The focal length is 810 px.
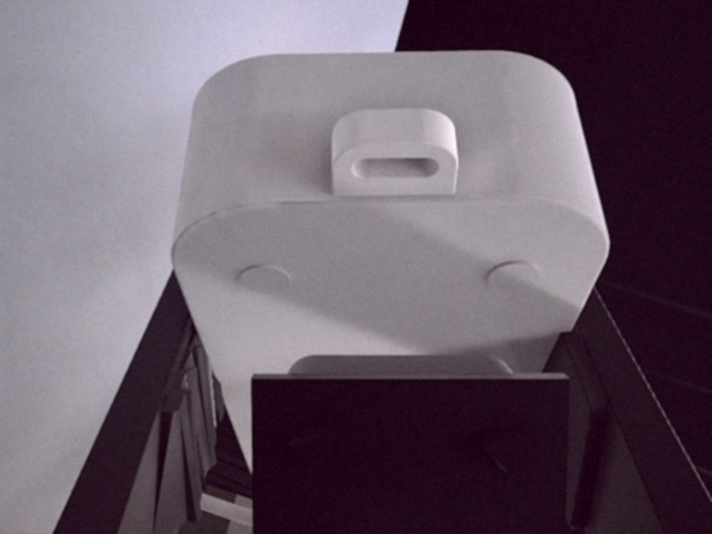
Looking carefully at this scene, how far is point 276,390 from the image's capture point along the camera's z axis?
6.9 cm

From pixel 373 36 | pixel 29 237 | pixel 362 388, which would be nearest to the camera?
pixel 362 388

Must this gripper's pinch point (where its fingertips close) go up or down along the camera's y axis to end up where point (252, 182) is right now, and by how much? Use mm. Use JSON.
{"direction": "up", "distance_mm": 24}

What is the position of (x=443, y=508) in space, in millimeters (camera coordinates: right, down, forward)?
(8, 21, 70)

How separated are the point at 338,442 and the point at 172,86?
0.917ft

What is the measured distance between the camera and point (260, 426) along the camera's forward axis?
0.069m

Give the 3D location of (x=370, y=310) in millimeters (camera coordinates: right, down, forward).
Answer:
(2, 7, 141)

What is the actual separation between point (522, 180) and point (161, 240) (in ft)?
0.911

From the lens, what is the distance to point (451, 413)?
6.9 centimetres

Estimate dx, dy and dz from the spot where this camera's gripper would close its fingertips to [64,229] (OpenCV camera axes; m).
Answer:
(-0.106, -0.025, 0.105)

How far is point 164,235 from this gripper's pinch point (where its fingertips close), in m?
0.217

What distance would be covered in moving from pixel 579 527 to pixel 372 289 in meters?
0.056

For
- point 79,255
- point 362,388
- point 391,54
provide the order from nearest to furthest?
point 362,388 → point 391,54 → point 79,255

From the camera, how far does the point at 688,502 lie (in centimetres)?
11.1

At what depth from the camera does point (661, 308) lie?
1896mm

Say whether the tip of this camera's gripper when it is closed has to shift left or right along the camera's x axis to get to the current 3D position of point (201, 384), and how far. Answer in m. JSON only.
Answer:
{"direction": "left", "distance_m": 0.033}

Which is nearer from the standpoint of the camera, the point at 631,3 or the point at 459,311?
the point at 459,311

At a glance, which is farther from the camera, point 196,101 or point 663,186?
point 663,186

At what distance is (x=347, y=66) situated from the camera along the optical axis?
128 millimetres

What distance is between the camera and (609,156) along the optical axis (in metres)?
1.788

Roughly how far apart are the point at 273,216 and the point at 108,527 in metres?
0.047

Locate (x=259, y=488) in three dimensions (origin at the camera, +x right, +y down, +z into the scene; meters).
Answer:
(-0.008, 0.019, 0.070)

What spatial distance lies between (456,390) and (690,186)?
185.4 cm

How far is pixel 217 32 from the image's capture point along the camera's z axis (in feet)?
1.144

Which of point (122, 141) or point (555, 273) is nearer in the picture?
point (555, 273)

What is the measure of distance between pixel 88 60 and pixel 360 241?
0.567 feet

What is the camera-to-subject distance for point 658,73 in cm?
170.7
